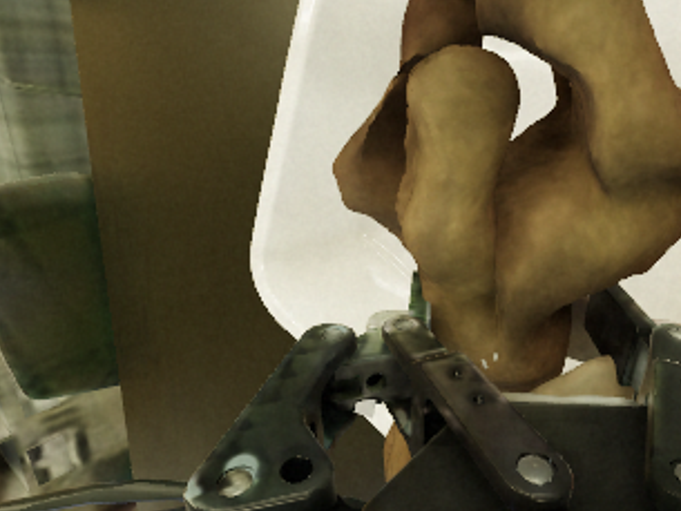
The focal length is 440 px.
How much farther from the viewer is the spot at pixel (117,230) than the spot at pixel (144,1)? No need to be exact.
The spot at pixel (117,230) is 22 cm farther back.
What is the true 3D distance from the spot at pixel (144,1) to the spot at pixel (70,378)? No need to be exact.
Best guess: 70 cm.
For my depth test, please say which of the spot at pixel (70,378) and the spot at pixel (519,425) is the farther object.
I'd go with the spot at pixel (70,378).
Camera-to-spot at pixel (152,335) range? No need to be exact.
The camera is 78 cm from the spot at pixel (152,335).
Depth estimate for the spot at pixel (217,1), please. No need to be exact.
Roughly 46 cm.
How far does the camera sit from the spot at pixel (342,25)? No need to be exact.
I'd say 26 cm.
